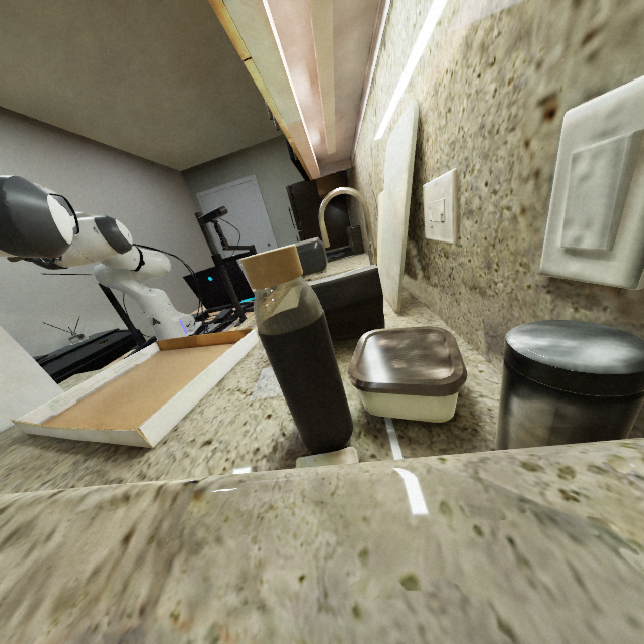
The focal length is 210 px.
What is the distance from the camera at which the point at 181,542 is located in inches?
4.03

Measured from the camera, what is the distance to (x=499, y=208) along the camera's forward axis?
0.235m

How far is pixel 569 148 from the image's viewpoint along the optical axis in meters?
0.152

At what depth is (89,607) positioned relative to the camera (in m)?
0.090

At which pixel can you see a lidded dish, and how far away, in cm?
(375, 408), 26.3 cm

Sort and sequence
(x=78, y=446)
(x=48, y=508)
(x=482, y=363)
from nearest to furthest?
(x=48, y=508) < (x=482, y=363) < (x=78, y=446)

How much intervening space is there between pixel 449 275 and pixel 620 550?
0.375 metres

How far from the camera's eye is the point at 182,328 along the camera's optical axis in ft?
3.194

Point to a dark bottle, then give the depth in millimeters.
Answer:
(291, 307), 182 millimeters

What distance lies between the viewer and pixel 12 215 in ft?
0.820

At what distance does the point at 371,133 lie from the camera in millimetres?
730

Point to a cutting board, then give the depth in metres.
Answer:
(391, 259), 0.555 metres

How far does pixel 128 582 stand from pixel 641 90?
0.353 m

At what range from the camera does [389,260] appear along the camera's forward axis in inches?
22.71

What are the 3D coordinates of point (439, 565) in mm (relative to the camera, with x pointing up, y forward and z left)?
(-88, 77, -43)

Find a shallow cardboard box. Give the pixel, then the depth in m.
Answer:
[82, 413], 0.475 m

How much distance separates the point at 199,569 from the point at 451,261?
1.455 ft

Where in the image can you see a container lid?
[419,362]

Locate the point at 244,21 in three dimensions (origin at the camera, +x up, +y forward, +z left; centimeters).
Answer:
(51.0, 35.8, 13.2)

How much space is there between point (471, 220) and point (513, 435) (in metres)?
0.263

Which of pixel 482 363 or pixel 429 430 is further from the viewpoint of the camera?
pixel 482 363

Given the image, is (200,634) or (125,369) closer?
(200,634)
